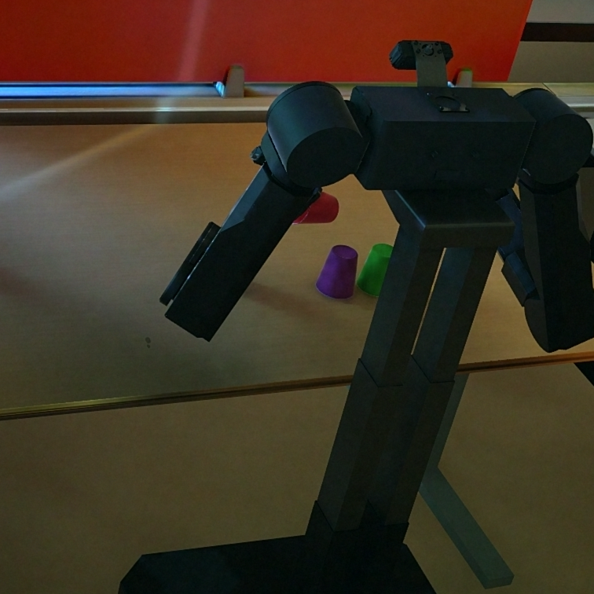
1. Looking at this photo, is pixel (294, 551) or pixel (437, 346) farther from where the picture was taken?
Pixel (294, 551)
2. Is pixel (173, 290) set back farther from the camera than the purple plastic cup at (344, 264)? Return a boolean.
False
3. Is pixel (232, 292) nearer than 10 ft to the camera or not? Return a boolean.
True
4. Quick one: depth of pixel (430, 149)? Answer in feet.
7.3 ft
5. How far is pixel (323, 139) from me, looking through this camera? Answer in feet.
7.1 ft
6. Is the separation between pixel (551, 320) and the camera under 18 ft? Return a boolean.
True
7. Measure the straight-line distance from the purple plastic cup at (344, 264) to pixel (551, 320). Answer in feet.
1.5 ft
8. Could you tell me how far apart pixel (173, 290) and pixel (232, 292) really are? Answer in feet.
0.3 ft
